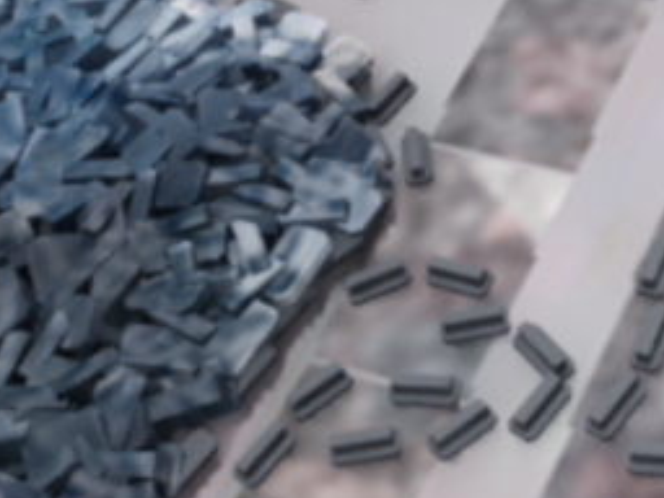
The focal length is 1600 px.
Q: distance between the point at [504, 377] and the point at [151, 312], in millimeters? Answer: 31
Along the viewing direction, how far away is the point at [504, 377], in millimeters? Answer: 131
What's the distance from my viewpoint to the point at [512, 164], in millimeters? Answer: 144
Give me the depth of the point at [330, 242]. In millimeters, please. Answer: 139
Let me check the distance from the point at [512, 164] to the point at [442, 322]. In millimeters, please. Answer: 19
